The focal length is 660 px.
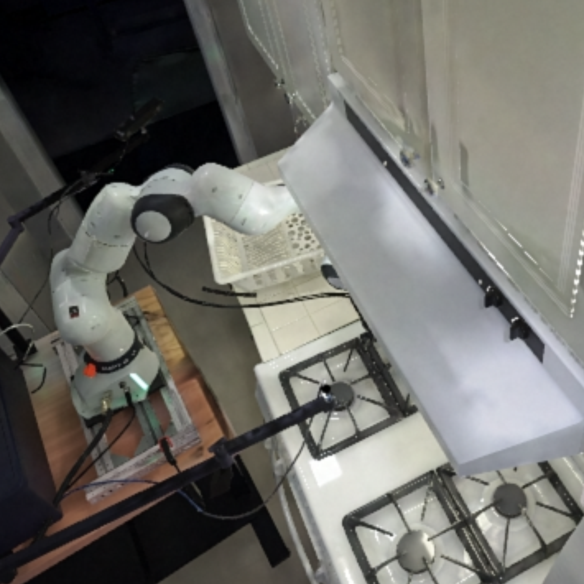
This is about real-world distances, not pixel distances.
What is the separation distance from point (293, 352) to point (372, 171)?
75.3cm

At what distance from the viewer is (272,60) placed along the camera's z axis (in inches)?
66.99

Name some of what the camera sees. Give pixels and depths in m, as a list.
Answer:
- burner grate [479, 570]: 1.333 m

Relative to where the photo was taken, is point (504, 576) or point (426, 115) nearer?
point (426, 115)

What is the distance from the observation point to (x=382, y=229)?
1.047 m

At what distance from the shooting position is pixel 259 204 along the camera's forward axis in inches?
52.74

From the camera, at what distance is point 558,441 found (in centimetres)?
80.3

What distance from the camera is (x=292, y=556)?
2.379 meters

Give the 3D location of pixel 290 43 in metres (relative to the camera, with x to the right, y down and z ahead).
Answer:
(-0.004, -0.548, 1.416)

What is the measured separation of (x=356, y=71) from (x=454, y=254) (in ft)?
1.192

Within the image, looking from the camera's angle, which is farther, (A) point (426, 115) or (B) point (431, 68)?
(A) point (426, 115)

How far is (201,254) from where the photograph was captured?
3.337 metres

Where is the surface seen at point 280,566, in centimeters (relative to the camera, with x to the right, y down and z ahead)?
(-2.4, 90.3, 236.9)

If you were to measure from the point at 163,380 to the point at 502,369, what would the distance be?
1140 millimetres

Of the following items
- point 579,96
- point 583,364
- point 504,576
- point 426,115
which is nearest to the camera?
point 579,96

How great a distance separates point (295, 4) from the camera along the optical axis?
1.235 meters

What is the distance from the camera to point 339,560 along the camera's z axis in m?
1.429

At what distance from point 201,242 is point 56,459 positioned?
175.2 centimetres
